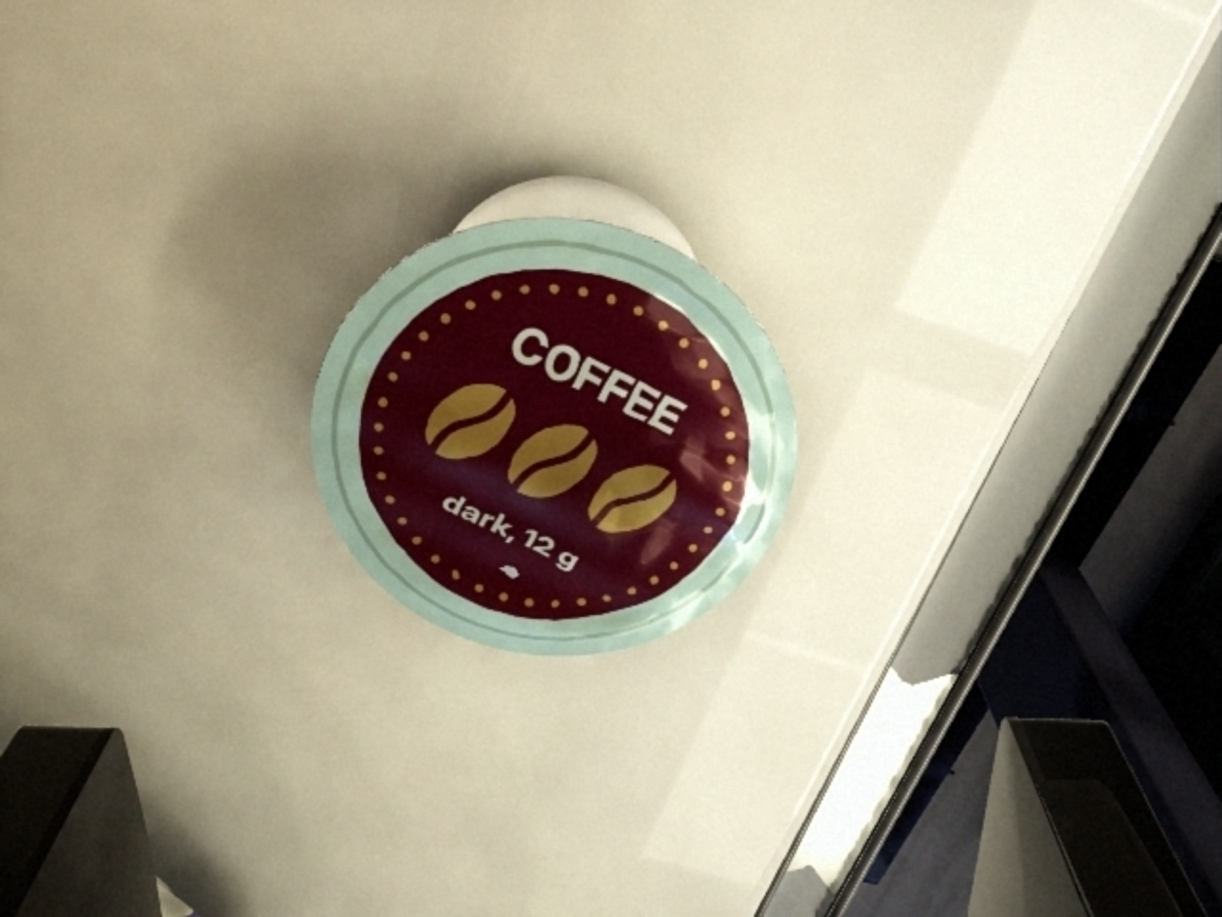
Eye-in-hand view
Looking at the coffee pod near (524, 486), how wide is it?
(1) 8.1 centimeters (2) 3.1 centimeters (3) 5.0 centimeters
3
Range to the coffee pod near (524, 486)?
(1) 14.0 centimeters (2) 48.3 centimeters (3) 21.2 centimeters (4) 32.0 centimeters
1
